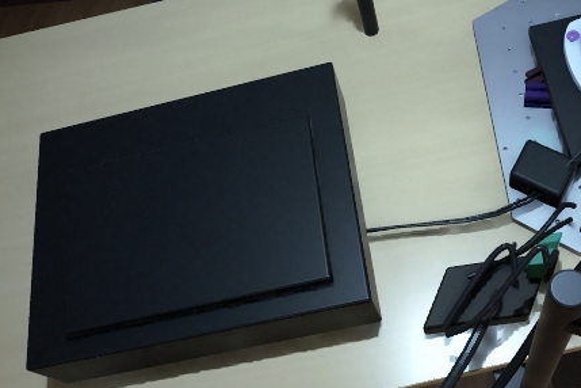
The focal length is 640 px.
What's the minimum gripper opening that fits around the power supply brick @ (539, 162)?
About 7.3 cm
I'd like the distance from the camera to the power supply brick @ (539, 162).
About 81.6 cm
